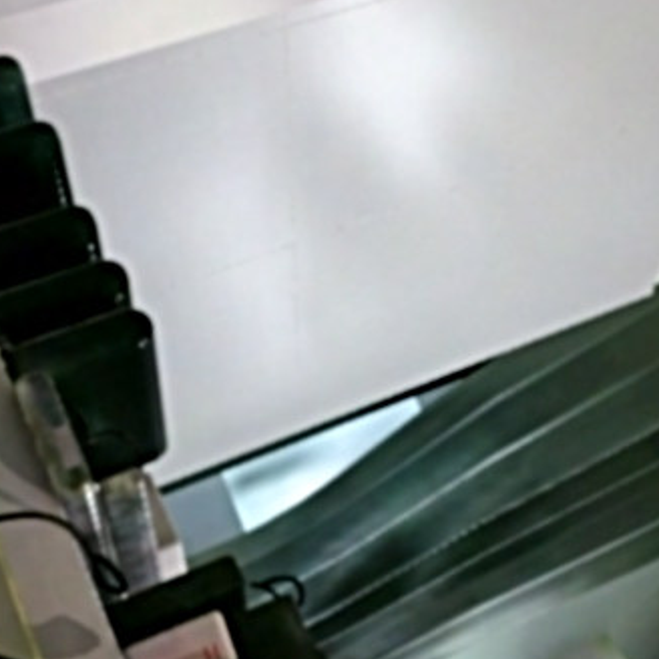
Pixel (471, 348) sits 6.3 feet from the camera.
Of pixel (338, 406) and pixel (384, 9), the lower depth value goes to pixel (384, 9).
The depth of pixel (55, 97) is 4.2 feet.
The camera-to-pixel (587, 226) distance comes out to 6.0 feet.
